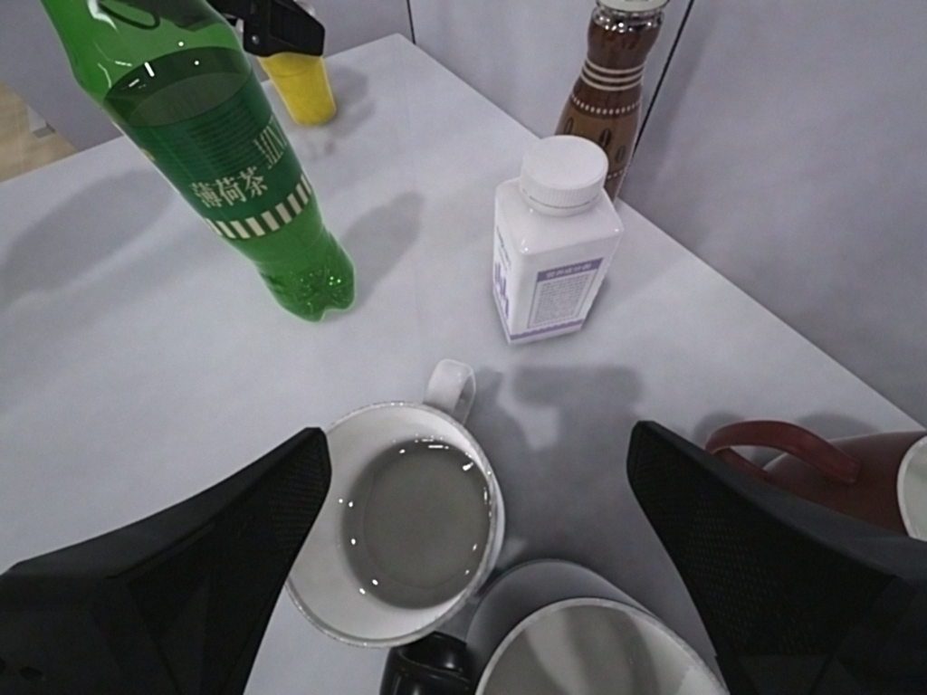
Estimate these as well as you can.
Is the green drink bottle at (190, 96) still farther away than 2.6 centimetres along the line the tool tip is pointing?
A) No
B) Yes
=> B) Yes
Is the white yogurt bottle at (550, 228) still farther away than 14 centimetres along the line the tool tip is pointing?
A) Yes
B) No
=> B) No
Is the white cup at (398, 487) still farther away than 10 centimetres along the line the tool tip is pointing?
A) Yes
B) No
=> B) No
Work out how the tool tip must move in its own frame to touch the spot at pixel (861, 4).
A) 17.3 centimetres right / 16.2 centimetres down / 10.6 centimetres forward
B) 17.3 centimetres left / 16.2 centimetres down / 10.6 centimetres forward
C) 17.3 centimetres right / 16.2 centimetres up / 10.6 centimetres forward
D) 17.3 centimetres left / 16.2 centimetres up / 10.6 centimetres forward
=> C) 17.3 centimetres right / 16.2 centimetres up / 10.6 centimetres forward
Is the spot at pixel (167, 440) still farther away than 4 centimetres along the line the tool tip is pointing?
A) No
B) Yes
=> B) Yes
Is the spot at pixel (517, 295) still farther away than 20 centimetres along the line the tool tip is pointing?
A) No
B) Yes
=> A) No
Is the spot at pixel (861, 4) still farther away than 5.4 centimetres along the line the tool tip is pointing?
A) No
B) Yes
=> B) Yes
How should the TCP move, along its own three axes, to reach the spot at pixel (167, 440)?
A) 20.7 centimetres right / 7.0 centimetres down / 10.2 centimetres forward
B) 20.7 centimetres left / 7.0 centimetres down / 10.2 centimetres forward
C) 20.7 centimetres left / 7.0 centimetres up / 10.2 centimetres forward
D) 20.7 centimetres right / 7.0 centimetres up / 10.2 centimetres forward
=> B) 20.7 centimetres left / 7.0 centimetres down / 10.2 centimetres forward
